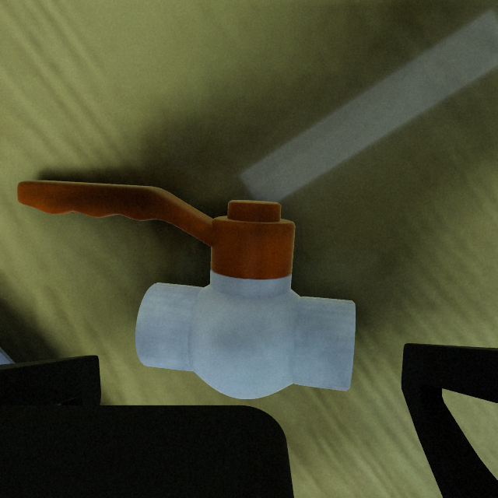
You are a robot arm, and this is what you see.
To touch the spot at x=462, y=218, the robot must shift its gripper 2.8 inches right, 1.6 inches up and 1.1 inches forward.
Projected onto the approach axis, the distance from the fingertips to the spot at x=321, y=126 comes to 1.2 inches.
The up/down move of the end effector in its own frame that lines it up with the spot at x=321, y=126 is 2.8 inches up.
